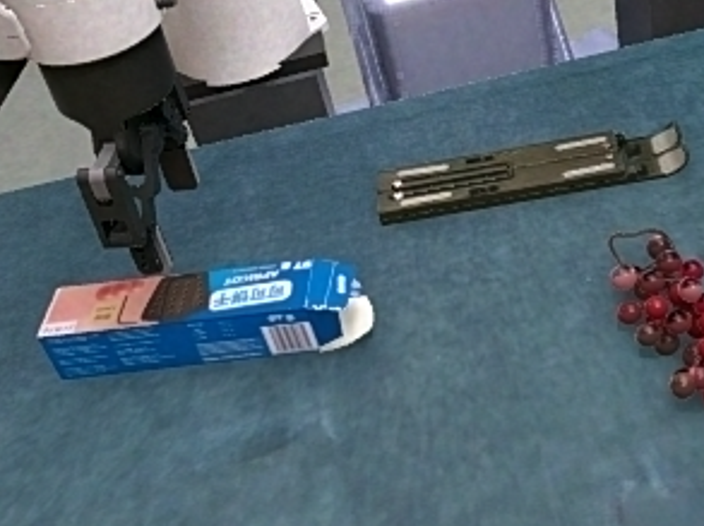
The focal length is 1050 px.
- Edge to edge, how wide is the biscuit box at (159,308), in meters?
- Just about 0.067 meters.
- Can u tell how long the biscuit box at (159,308) is
I need it in meters.
- About 0.240 meters, I think.
- How far does the camera sit from the folded laptop stand, in meters?
- It's 0.870 meters away.
